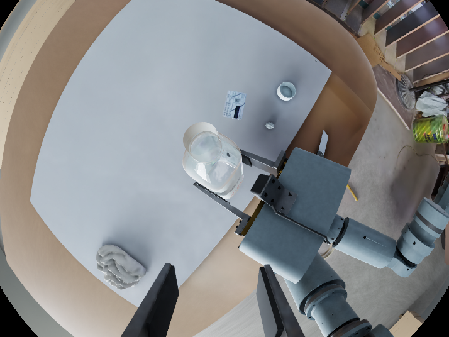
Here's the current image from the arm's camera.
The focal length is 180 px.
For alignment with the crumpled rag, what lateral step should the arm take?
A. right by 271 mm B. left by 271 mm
B
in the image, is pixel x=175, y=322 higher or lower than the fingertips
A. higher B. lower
B
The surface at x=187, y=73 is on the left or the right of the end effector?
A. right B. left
B
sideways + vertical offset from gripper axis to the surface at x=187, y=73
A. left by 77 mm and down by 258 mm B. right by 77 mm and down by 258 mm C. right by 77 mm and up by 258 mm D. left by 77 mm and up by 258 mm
D
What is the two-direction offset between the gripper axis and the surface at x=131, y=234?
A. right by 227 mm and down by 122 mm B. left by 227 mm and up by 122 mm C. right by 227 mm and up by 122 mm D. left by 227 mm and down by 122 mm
D
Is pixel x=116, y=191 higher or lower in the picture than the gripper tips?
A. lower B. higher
B
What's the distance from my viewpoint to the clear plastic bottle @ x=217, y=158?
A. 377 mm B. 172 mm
B
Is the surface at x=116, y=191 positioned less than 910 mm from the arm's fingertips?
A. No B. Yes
B
